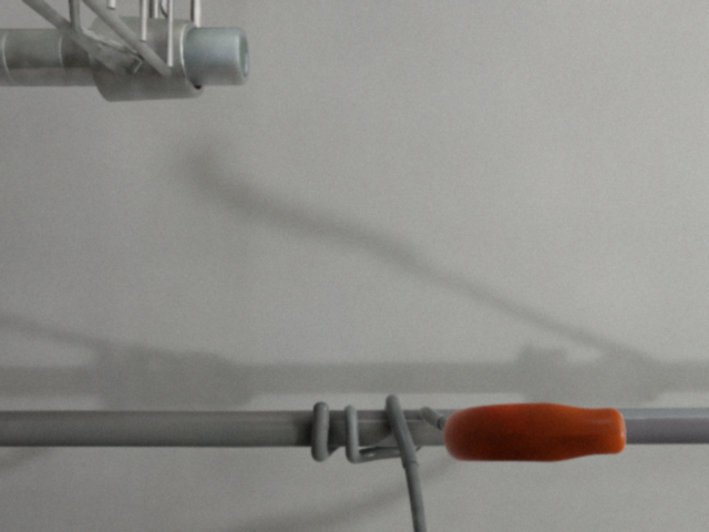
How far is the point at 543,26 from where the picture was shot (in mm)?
612

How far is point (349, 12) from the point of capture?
61.6 centimetres

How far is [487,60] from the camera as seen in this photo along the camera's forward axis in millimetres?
618

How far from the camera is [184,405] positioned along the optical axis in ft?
2.225

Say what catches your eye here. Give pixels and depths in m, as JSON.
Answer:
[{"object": "gray rod", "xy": [575, 432], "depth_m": 0.204}]

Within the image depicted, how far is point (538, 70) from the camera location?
618mm

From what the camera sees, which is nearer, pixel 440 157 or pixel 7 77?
pixel 7 77

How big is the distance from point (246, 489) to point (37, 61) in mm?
510

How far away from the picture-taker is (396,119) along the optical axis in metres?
0.629

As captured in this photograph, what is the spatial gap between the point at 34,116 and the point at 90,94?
0.059 meters

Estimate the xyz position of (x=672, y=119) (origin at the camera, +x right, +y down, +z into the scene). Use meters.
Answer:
(0.296, -0.136, 0.620)

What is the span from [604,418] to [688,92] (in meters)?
0.516

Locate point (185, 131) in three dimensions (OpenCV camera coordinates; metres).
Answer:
(-0.161, -0.129, 0.637)

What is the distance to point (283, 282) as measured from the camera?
0.656 meters

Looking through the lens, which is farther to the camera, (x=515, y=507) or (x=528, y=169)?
(x=515, y=507)

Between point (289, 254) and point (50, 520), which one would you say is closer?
point (289, 254)

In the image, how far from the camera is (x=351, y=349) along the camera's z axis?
2.180 ft

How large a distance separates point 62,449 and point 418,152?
471 millimetres
